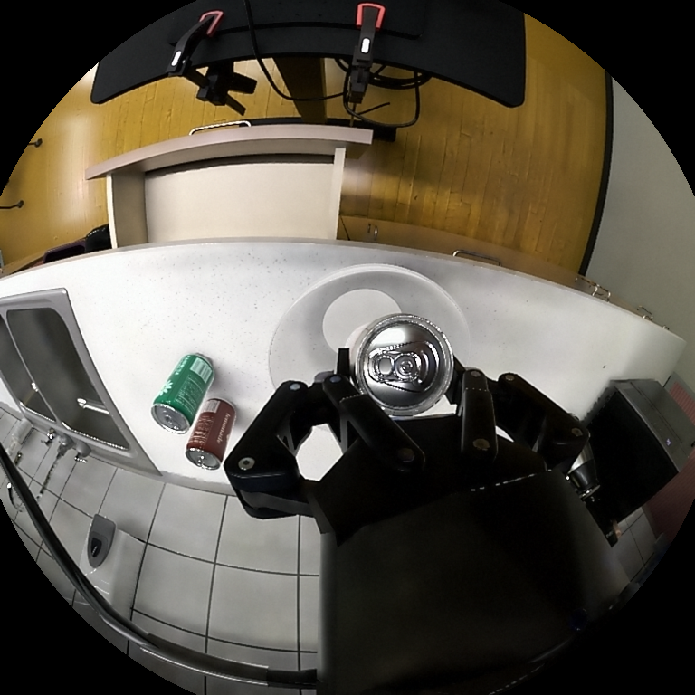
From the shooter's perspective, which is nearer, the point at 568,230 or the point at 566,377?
the point at 566,377

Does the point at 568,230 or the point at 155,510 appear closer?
the point at 155,510

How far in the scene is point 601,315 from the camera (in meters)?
0.33

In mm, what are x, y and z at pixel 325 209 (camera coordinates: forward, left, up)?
(381, 36, 223)

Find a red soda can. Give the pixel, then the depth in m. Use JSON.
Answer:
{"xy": [215, 432], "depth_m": 0.319}

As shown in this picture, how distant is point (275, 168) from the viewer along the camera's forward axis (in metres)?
0.34

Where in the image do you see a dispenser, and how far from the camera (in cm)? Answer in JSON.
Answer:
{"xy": [113, 526], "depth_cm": 32.2}

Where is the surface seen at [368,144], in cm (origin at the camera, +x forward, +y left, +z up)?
(23.4, -2.4, 23.2)

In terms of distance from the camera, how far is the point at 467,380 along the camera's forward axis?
0.376ft

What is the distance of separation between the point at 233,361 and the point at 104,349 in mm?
260

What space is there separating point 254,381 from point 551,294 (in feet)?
1.51

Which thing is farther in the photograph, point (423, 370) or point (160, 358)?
point (160, 358)

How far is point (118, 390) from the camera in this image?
36.0 cm

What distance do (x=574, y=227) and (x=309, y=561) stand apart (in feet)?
6.34

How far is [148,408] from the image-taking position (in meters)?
0.39

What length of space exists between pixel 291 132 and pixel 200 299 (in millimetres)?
228

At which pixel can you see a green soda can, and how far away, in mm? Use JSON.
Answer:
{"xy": [181, 389], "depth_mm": 265}

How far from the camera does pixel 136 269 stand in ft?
0.81

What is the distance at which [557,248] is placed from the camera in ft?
3.54

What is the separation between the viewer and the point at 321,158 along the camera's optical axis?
1.090 feet
